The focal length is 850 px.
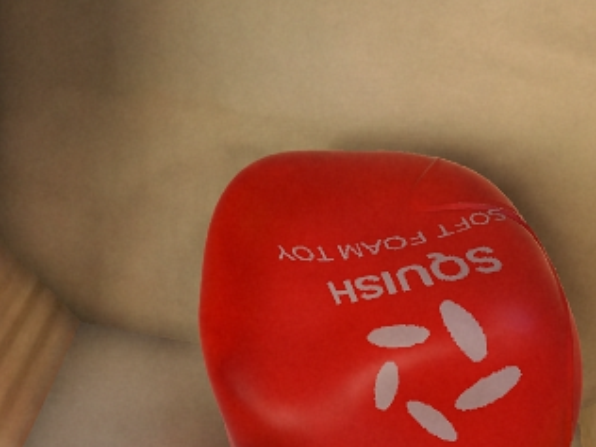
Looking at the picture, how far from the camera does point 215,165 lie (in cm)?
13.9

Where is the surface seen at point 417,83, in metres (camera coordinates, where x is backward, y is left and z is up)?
(-0.127, -0.018, 0.021)

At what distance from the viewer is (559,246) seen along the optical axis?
14.0 centimetres

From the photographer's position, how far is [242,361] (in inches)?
4.01

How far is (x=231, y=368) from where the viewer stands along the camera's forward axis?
0.102 meters

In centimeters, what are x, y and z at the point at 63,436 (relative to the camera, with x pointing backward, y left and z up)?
(-13.8, 3.7, -3.4)

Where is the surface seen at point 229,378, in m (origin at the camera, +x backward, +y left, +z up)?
(-0.102, 0.008, -0.019)

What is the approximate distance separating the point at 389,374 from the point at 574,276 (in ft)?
0.200

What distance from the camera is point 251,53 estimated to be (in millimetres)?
127

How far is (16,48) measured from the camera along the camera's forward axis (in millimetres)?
131

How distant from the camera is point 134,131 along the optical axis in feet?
0.449

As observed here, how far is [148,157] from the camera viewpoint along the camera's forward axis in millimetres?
139

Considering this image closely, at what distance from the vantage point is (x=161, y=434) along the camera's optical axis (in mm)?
142

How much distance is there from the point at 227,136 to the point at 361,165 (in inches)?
1.13

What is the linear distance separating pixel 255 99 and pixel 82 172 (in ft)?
0.105
